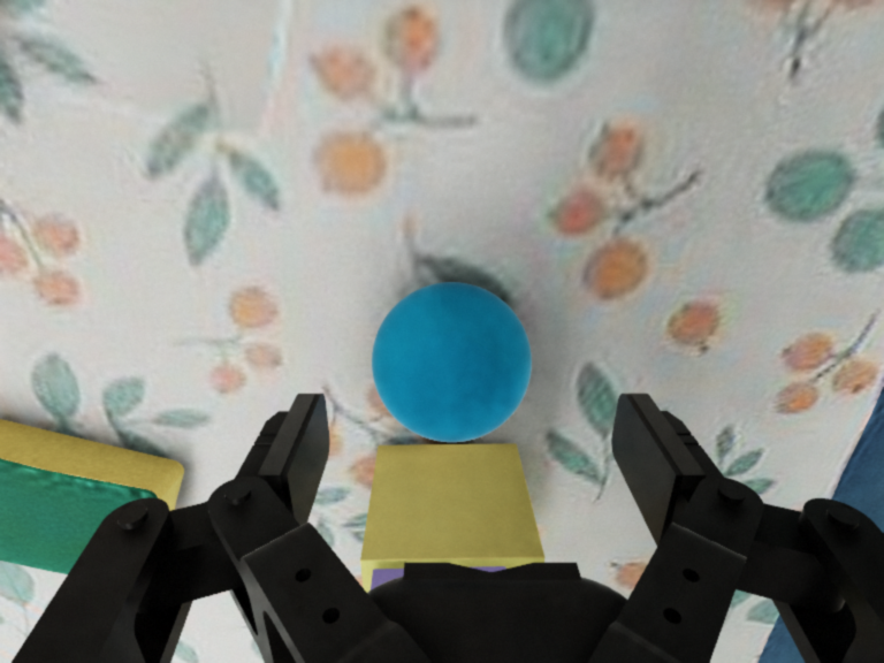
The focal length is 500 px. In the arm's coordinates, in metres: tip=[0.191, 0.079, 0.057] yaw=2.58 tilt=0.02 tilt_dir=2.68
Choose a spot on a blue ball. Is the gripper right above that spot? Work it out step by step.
Blue ball: pixel (434, 352)
Where the gripper would land: (467, 381)
Error right in the picture ~ -0.011 m
Error up in the picture ~ 0.008 m
Picture right, in the arm's axes = (cos(yaw), sin(yaw)) = (cos(2.58), sin(2.58)) = (-0.846, 0.533)
Picture up, in the arm's axes = (-sin(yaw), cos(yaw)) = (-0.533, -0.846)
Move = error right * picture right + error up * picture up = -0.011 * (-0.846, 0.533) + 0.008 * (-0.533, -0.846) = (0.005, -0.013) m
New position = tip + move = (0.191, 0.079) + (0.005, -0.013) = (0.196, 0.066) m
Length of the move = sqrt(0.005**2 + (-0.013)**2) = 0.014 m
Lined up (within 0.02 m)? 0.014 < 0.02, so yes
